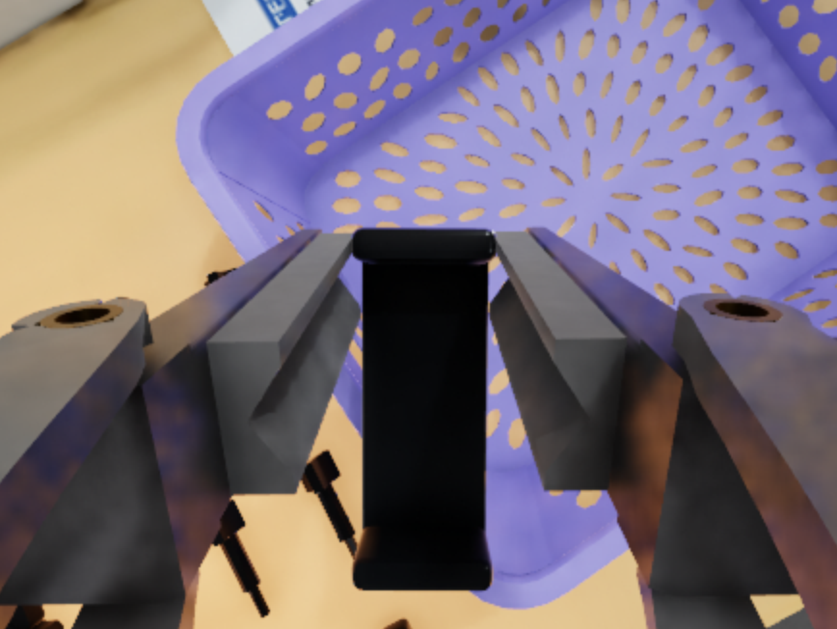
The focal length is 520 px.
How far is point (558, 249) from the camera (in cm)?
9.1
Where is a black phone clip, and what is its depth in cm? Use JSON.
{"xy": [429, 537], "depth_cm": 11.9}
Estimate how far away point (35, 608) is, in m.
0.203
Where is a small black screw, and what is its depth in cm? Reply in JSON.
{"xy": [234, 556], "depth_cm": 20.1}
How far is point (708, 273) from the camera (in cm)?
21.3
